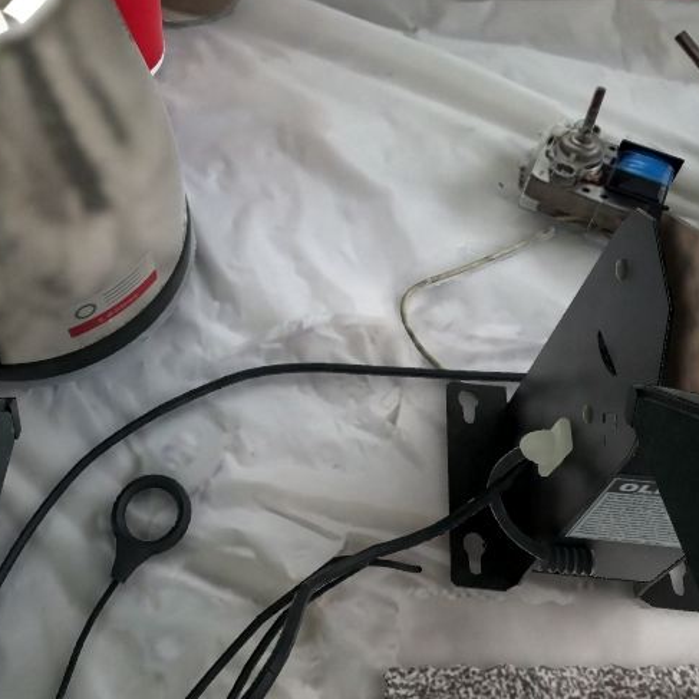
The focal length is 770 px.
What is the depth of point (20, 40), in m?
0.285
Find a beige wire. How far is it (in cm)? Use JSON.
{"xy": [435, 277], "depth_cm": 44.7}
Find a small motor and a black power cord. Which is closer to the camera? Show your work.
Small motor: at (564, 164), depth: about 45.6 cm
Black power cord: at (16, 550), depth: about 35.7 cm
Depths: 35.7 < 45.6
Closer to the camera: black power cord
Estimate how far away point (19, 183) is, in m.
0.315
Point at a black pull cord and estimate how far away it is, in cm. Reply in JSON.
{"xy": [131, 557], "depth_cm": 35.3}
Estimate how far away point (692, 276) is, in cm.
21.4
